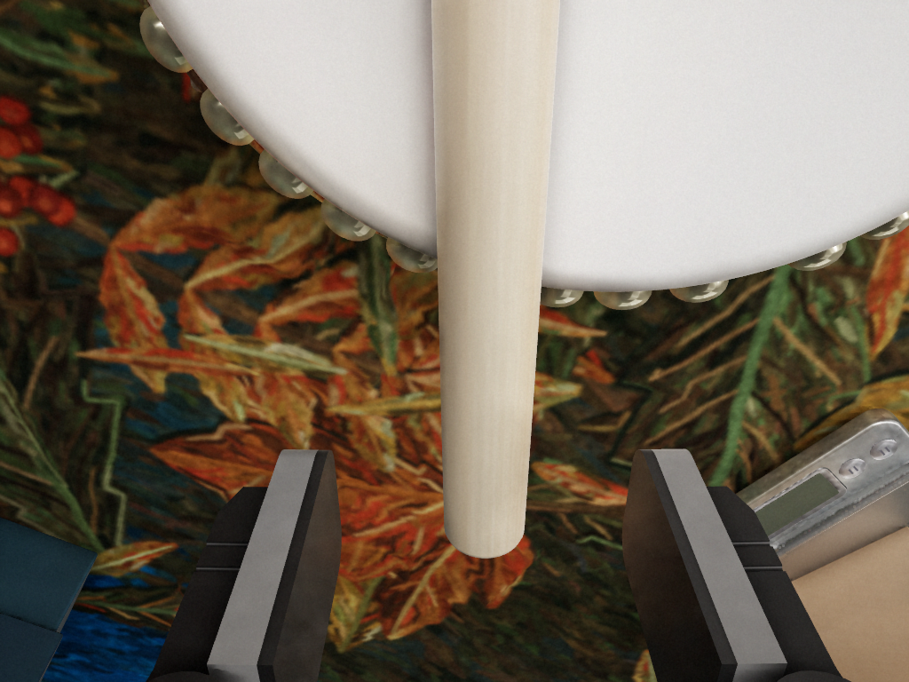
> how far forward must the claw go to be level with the point at (585, 191)
Tell me briefly.
0.031 meters.
> Euclidean distance, fingertips → the wooden drum stick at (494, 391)? Tell me briefly.
0.019 meters from the fingertips.
> How far does the point at (549, 509) sit to either side of the jaws? Tell me briefly.
Roughly 0.034 meters to the right.
> how far to the point at (388, 661) from gripper tips in each direction
Reply in plain English.
Approximately 0.035 meters to the left, 0.230 meters down and 0.147 meters forward.
> How far must the end effector move forward until its tips are level with the point at (549, 509)? Tell me briefly.
About 0.146 meters.
